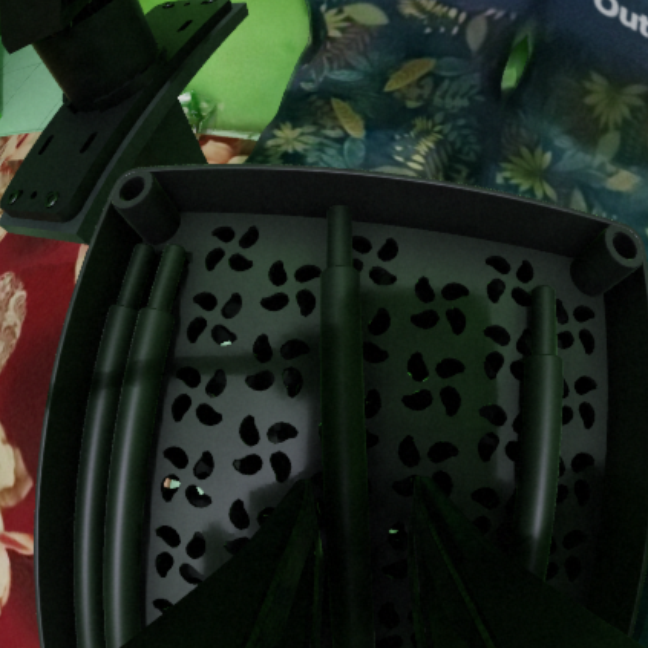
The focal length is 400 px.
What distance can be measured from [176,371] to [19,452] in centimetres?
83.6

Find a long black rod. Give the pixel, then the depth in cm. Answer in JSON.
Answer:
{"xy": [337, 327], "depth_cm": 10.7}

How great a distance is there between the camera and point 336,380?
0.10 metres

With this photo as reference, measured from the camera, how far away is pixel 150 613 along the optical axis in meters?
0.10

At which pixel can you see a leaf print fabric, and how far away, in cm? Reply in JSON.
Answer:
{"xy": [429, 34], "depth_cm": 47.0}

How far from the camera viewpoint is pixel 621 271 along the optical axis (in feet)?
0.32

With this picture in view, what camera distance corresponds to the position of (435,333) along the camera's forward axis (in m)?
0.12

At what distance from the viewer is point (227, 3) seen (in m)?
0.22

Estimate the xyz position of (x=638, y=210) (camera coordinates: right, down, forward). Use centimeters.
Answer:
(49.4, -20.2, 49.4)

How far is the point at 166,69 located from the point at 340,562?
260 mm

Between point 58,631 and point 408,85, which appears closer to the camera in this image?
point 58,631

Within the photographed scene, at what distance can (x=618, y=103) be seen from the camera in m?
0.43

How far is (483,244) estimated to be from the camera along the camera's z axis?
12.5 centimetres

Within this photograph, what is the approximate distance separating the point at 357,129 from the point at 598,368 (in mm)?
561

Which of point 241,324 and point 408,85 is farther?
point 408,85

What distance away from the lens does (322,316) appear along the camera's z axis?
0.11 metres

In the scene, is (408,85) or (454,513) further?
(408,85)

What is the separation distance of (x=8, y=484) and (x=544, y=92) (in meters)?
1.22

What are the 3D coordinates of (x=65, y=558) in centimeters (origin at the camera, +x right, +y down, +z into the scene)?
(-8.4, 6.8, 9.3)
